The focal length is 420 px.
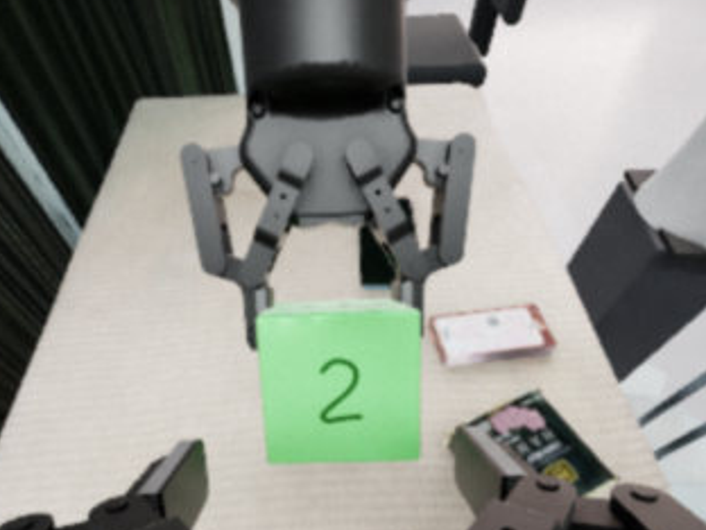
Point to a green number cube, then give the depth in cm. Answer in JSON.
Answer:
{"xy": [363, 379], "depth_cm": 17.6}

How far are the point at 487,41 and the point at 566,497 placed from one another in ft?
5.715

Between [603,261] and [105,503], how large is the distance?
2.430 feet

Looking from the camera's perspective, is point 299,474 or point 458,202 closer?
point 458,202

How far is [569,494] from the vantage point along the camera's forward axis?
88mm

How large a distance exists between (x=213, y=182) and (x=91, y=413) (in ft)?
1.044

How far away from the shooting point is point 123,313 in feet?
1.542

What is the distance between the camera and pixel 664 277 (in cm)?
60.6

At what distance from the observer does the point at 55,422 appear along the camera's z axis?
37.0 cm

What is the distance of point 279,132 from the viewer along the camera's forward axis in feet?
0.691

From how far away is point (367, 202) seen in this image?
0.687ft

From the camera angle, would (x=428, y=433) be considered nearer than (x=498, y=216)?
Yes

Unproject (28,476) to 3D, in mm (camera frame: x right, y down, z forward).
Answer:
(-297, 194, 331)

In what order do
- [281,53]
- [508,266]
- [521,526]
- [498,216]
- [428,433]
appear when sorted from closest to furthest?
1. [521,526]
2. [281,53]
3. [428,433]
4. [508,266]
5. [498,216]

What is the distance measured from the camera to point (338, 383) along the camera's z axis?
17.6 centimetres

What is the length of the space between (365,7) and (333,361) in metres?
0.138

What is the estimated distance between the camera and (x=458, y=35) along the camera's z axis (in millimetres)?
1645

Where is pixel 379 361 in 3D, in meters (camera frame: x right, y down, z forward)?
(0.011, 0.044, 0.177)
